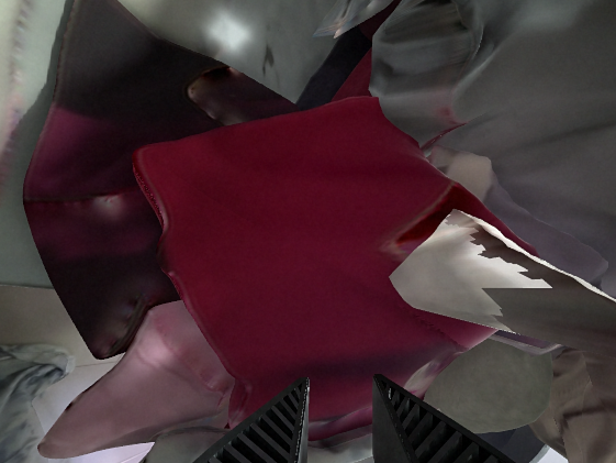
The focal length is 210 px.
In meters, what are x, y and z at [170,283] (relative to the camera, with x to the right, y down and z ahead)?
(-0.081, 0.032, 0.135)

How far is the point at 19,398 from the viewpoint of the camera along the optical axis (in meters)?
0.90

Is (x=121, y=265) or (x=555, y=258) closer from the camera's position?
(x=555, y=258)

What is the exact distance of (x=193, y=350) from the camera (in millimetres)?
105

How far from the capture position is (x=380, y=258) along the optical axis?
0.238ft

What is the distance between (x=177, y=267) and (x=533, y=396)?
0.15m

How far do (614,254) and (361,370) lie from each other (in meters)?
0.10

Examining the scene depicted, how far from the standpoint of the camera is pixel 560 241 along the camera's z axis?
63mm

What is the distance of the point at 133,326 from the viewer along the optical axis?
133mm

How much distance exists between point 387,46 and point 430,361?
164 millimetres

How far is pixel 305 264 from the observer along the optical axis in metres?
0.09

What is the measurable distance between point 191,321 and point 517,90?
0.17 metres

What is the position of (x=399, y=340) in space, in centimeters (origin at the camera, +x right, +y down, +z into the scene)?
(3.8, 4.4, 8.2)

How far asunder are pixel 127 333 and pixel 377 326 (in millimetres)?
146

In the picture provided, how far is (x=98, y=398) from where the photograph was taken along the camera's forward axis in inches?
4.02

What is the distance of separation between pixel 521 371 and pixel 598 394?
0.02 metres

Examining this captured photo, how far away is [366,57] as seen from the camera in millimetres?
153

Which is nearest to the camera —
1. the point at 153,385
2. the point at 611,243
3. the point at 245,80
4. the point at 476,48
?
the point at 611,243

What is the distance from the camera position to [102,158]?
0.11m

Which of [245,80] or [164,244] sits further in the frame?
[245,80]

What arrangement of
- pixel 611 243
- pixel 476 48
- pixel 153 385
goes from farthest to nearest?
1. pixel 153 385
2. pixel 476 48
3. pixel 611 243

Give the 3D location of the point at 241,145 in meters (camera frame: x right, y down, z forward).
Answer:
(-0.031, -0.041, 0.108)

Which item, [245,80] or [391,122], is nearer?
[391,122]
